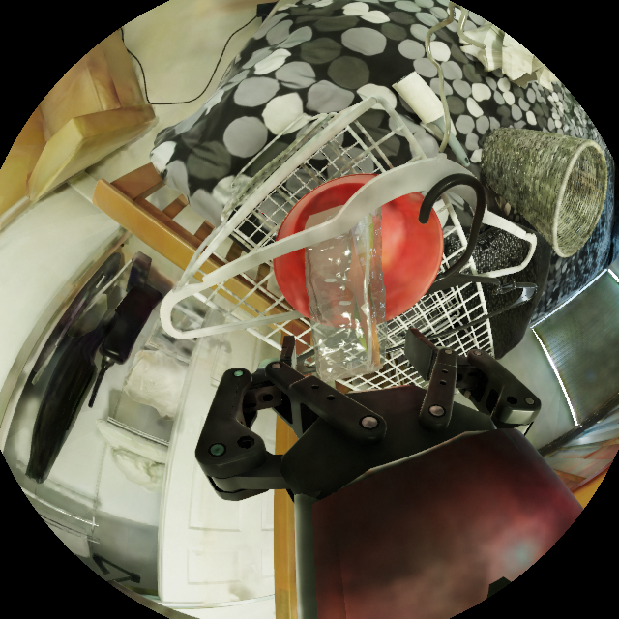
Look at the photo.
the white clothes hanger near (x=360, y=207) distance to camera: 12cm
distance camera to the lint roller near (x=420, y=103): 28cm
the white wire rack near (x=335, y=113) depth (from camera): 25cm
distant one of the black clothes hanger near (x=445, y=279), pixel (x=179, y=272): pixel (x=179, y=272)
the white clothes hanger near (x=360, y=207) → pixel (x=359, y=410) length: 10cm
